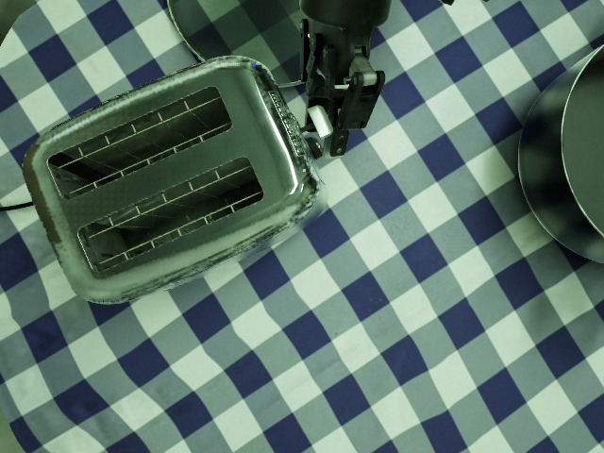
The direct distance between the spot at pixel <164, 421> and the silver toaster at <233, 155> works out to 340 mm.
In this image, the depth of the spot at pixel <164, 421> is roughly 501 mm.
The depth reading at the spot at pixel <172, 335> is 506 mm.
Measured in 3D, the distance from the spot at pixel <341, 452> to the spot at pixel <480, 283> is 250 mm.
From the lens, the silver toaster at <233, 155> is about 327 mm away.
